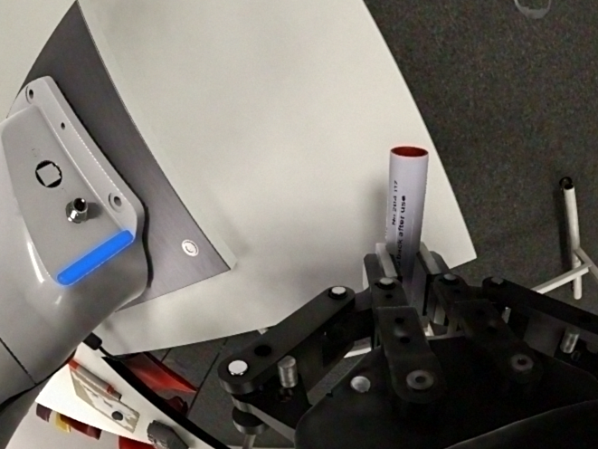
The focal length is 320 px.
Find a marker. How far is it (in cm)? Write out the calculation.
Position in the image: (400, 214)
Edge pixels: (386, 224), (422, 226)
Apparent size = sqrt((422 - 386)^2 + (226 - 224)^2) = 36 px
Physical size ≈ 1.7 cm
Depth = focal length * physical size / apparent size = 320 * 1.7 / 36 = 15.1 cm
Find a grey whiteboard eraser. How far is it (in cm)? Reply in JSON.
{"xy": [158, 434], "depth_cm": 47.1}
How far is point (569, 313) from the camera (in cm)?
8.8
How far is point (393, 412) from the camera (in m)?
0.062
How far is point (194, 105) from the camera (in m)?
0.197
